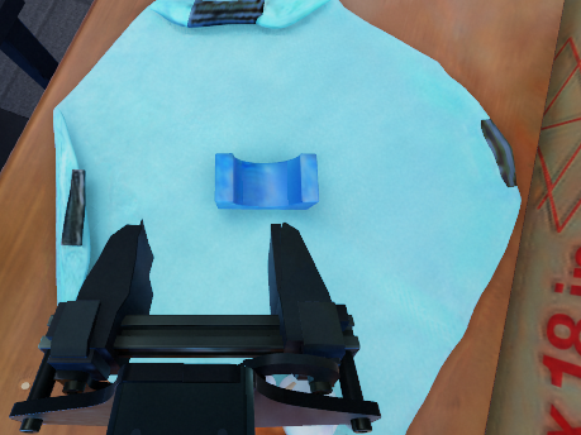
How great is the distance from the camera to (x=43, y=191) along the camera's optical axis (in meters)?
0.188

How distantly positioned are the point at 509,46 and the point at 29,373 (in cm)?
39.2

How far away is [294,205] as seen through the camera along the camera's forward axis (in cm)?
19.9

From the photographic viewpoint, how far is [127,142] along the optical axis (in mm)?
200

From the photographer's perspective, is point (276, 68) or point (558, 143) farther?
point (558, 143)

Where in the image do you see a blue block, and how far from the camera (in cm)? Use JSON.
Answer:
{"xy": [243, 180], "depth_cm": 19.8}

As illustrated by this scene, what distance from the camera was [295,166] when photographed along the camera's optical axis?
198mm

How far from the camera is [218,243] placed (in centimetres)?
20.4

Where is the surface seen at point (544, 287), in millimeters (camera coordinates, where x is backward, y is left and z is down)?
(-229, -143, 38)

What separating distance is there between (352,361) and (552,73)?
28.2 cm

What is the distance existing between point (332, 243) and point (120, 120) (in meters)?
0.163

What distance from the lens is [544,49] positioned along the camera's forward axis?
0.883ft

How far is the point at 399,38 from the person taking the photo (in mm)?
249

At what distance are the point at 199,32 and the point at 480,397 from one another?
29.7 cm

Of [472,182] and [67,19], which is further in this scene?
[67,19]

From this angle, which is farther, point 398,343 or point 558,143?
point 558,143

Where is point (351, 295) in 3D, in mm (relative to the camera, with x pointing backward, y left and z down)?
(-217, -32, 46)

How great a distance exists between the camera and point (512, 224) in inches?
9.48
